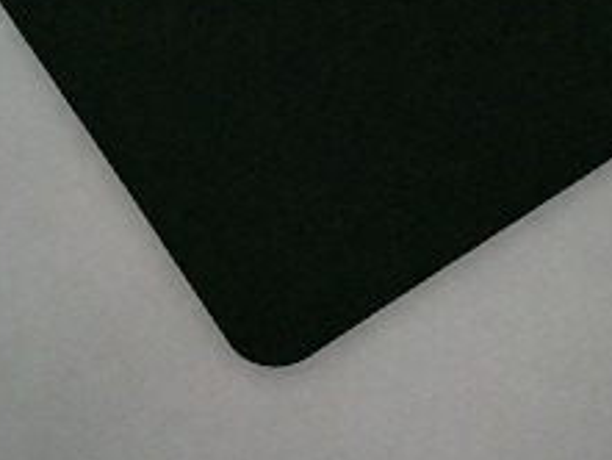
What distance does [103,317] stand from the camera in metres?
0.390

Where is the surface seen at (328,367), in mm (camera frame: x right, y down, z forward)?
(7, 44, 379)

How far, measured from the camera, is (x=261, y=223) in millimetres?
399

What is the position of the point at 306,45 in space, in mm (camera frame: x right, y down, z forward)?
(0, -68, 429)

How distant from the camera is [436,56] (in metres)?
0.425

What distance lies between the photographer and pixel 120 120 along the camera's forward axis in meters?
0.418

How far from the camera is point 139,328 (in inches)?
15.25

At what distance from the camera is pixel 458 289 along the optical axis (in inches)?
15.30

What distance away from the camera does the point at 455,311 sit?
1.264ft

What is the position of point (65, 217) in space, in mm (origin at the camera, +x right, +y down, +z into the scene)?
(-83, -4, 406)

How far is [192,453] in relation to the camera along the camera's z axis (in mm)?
369

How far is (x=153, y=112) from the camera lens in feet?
1.376

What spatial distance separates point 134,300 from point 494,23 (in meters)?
0.166
